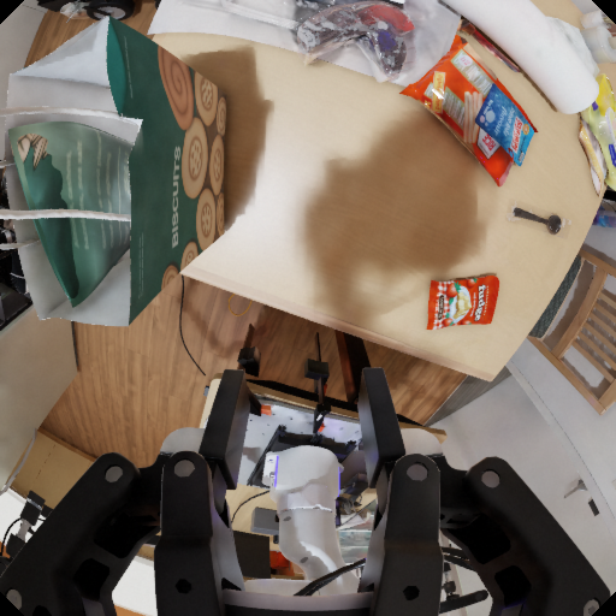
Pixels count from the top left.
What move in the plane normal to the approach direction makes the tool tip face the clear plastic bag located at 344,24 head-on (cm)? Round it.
right 5 cm, then up 27 cm
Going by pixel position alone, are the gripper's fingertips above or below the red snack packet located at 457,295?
below
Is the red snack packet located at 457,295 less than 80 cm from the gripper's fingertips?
yep
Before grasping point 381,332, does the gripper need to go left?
nope
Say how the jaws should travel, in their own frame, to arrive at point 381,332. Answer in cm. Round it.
right 14 cm, then down 21 cm, then forward 35 cm
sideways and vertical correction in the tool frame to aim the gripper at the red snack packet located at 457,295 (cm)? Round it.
right 26 cm, then down 12 cm
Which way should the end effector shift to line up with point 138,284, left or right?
left
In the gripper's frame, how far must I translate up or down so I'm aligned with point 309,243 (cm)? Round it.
down 4 cm
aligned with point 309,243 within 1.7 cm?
nope
